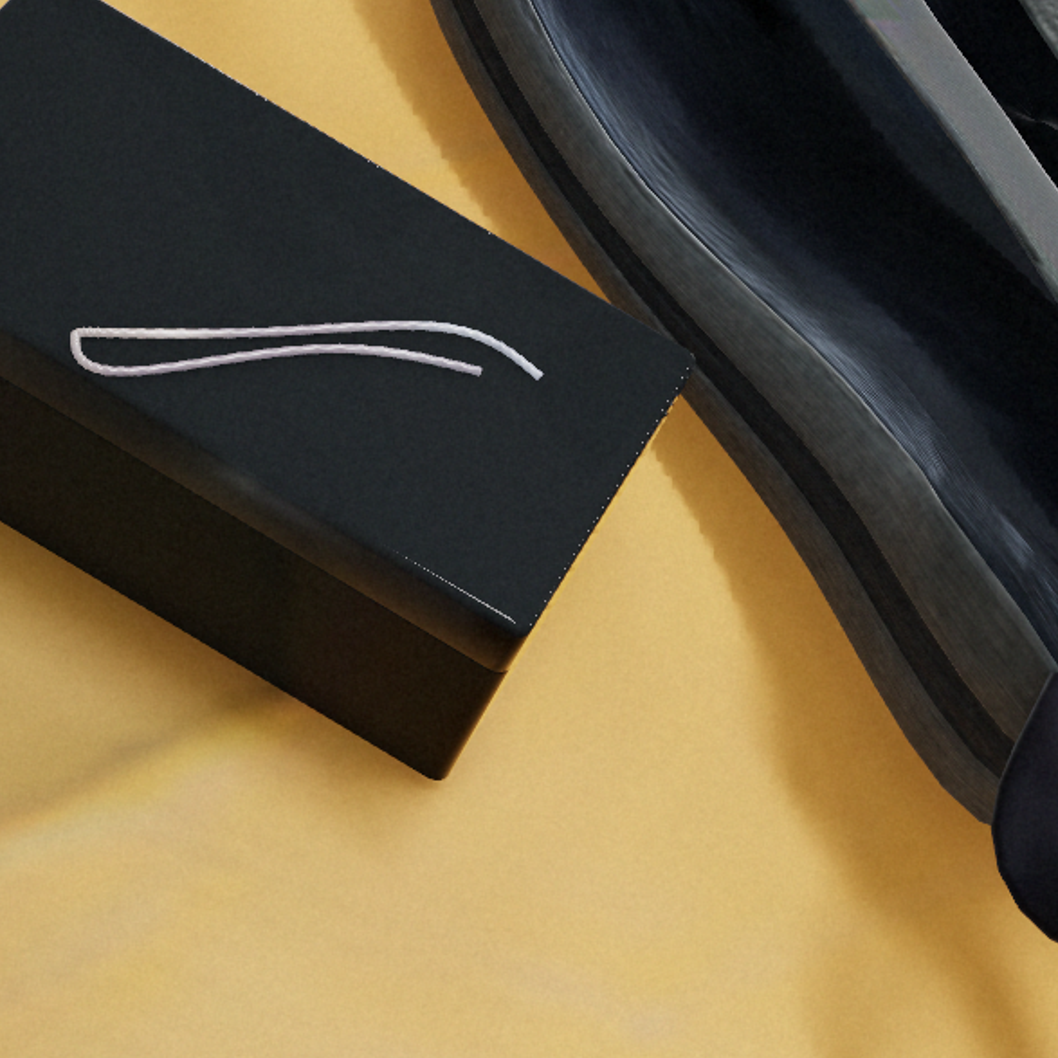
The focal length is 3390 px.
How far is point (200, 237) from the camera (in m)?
1.03
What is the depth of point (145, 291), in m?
1.00
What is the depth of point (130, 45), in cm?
106.8
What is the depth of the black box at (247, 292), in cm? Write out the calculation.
True size ≈ 15.9 cm
Edges: (82, 569), (338, 141)
Apparent size = sqrt((338 - 82)^2 + (569 - 141)^2) = 499 px
Distance = focal length * true size / apparent size = 3390 * 15.9 / 499 = 108.0 cm
